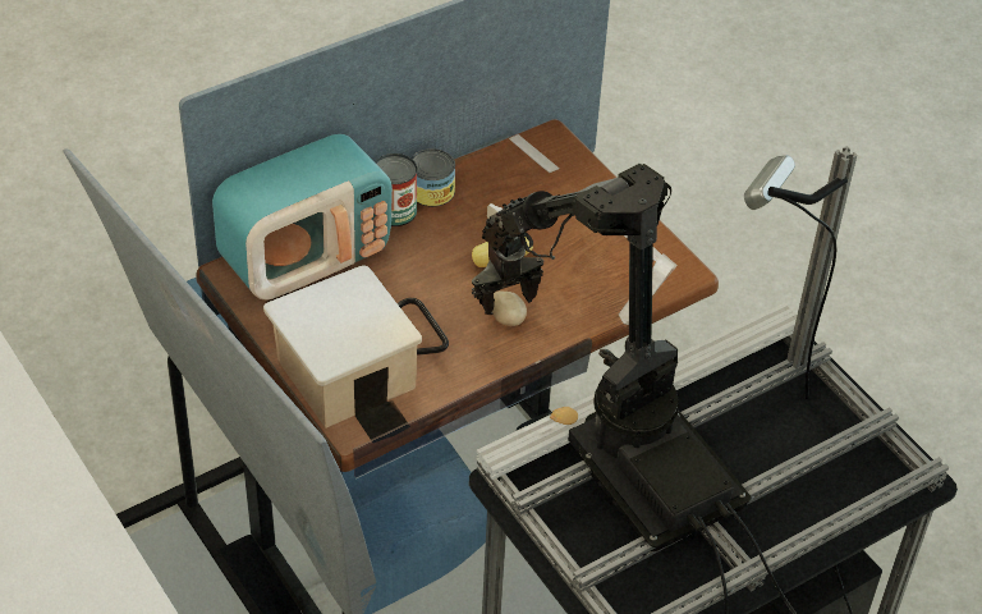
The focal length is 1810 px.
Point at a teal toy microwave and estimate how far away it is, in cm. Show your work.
Position in the image: (281, 207)
Opposite edges: (218, 251), (389, 179)
Apparent size = √((389 - 218)² + (251 - 179)²) = 186 px
Real size ≈ 24.6 cm
Depth = focal length · real size / apparent size = 1810 · 24.6 / 186 = 239.4 cm
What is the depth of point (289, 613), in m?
2.84
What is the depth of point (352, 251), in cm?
243.1
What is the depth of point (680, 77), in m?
3.78
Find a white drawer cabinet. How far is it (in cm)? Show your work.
Position in the image: (362, 328)
Opposite edges: (294, 382), (414, 326)
Apparent size = √((414 - 294)² + (382 - 326)²) = 132 px
Real size ≈ 17.4 cm
Depth = focal length · real size / apparent size = 1810 · 17.4 / 132 = 238.6 cm
